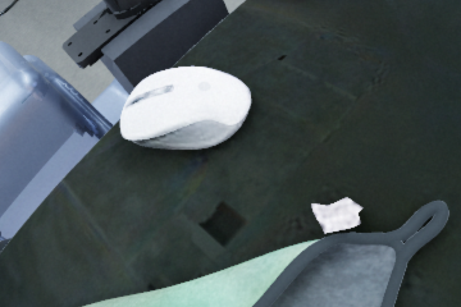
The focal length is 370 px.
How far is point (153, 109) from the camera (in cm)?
24.3
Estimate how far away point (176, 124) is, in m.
0.238
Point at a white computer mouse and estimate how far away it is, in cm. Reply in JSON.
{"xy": [215, 108], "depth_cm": 23.1}
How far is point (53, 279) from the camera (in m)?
0.256
